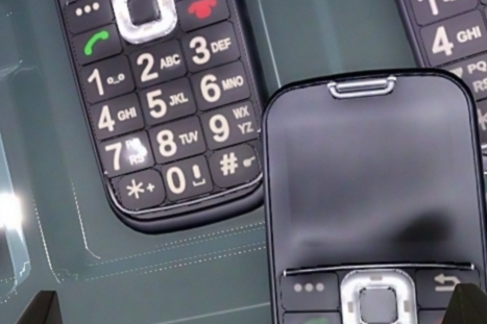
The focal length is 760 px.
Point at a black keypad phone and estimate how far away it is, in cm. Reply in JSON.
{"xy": [141, 105], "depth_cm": 21.8}
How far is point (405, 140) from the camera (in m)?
0.18
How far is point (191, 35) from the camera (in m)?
0.21
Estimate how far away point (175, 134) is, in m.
0.21
